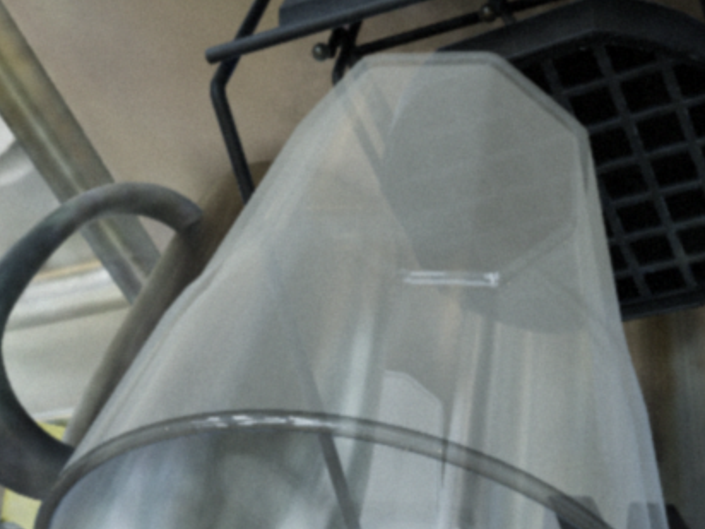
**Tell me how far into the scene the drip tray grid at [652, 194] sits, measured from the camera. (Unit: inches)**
Close to 11.8 inches.

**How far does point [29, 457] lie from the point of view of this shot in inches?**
Its depth is about 12.3 inches.

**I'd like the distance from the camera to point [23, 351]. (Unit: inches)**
It's roughly 26.8 inches from the lens.

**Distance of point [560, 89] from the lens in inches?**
Roughly 11.1 inches.

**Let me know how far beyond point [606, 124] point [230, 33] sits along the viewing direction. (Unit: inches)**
That's about 5.1 inches.

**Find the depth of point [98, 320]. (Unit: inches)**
Maybe 26.5 inches.

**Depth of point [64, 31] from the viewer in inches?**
Estimated at 16.9 inches.

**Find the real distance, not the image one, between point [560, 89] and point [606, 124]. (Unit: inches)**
Looks like 0.7 inches.

